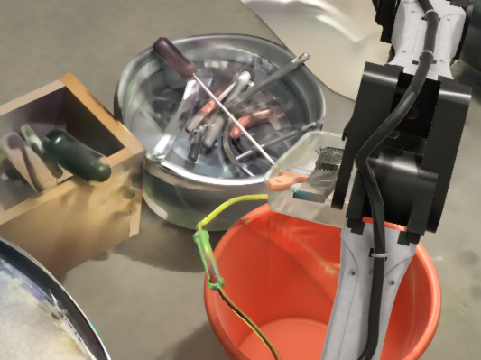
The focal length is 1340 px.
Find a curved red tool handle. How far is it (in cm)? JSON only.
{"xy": [244, 122], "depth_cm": 197.2}
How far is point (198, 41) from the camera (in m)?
2.024
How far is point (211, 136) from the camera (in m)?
1.942
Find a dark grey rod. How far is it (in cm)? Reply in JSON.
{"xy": [263, 84], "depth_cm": 198.1}
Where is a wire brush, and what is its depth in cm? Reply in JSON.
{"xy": [325, 180], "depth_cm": 142.7}
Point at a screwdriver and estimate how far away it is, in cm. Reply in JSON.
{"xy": [185, 69], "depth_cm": 197.3}
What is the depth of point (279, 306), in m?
1.875
